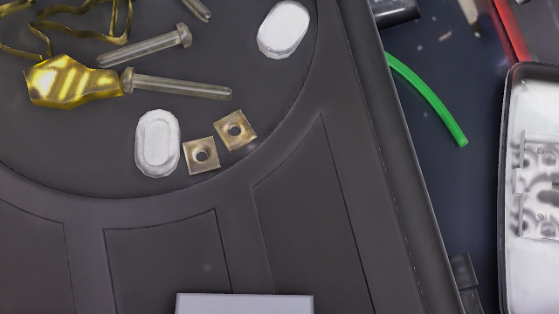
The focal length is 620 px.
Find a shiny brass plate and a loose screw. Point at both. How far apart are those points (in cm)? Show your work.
Shiny brass plate: pixel (60, 87), depth ~ 13.5 cm
Loose screw: pixel (199, 91), depth ~ 13.7 cm
Gap across the image ~ 3.0 cm
Depth gap = 13.7 - 13.5 = 0.2 cm
Total distance = sqrt(gap across the image**2 + depth gap**2) = sqrt(3.0**2 + 0.2**2) = 3.0 cm
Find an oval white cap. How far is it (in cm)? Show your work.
Position in the image: (271, 40)
Edge pixels: (266, 55), (300, 2)
Size in the image = sqrt((300 - 266)**2 + (55 - 2)**2) = 63 px
Actual size ~ 1.5 cm
Depth = focal length * actual size / size in the image = 620 * 1.5 / 63 = 14.8 cm
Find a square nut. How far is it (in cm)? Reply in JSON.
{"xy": [197, 146], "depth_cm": 13.5}
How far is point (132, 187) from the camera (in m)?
0.133
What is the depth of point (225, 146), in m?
0.137
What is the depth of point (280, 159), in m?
0.135
